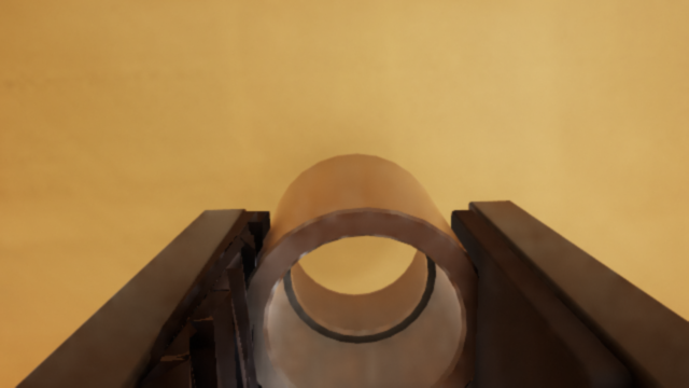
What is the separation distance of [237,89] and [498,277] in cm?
6.9

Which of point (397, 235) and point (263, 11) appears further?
point (263, 11)

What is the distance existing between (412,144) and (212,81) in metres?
0.043

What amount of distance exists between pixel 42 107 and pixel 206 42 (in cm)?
3.6

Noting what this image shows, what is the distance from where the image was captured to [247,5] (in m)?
0.102

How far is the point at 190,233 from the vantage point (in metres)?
0.068

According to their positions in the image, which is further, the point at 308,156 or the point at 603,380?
the point at 308,156

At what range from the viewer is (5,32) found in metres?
0.102

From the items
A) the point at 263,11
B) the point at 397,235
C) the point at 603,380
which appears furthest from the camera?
the point at 263,11

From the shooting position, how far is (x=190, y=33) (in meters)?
0.102

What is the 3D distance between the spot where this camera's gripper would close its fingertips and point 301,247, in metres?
0.023

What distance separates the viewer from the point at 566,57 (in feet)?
0.344

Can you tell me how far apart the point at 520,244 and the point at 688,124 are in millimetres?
73

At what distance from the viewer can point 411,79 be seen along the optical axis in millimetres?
105

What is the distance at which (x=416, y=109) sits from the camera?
0.350ft

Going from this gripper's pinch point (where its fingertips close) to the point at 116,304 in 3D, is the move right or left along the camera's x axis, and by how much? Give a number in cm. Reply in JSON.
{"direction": "left", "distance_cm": 2.3}

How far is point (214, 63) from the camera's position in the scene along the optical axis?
104 mm

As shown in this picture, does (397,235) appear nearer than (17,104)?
Yes

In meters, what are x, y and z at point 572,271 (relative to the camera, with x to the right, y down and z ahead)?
(0.023, 0.008, 0.052)

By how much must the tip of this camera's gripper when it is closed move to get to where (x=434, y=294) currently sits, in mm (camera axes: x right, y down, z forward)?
(12, 0, 0)

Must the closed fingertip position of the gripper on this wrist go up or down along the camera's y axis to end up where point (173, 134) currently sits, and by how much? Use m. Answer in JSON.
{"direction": "up", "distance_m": 0.028}

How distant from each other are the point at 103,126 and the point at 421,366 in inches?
3.07

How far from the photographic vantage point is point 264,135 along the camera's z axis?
0.107 m

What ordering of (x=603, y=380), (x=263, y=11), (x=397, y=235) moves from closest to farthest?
(x=603, y=380)
(x=397, y=235)
(x=263, y=11)

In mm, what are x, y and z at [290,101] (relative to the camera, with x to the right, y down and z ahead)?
(-11, -19, 106)

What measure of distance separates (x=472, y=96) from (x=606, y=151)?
0.031 m

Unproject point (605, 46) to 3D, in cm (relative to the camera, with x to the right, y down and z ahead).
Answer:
(5.2, -2.9, 10.4)
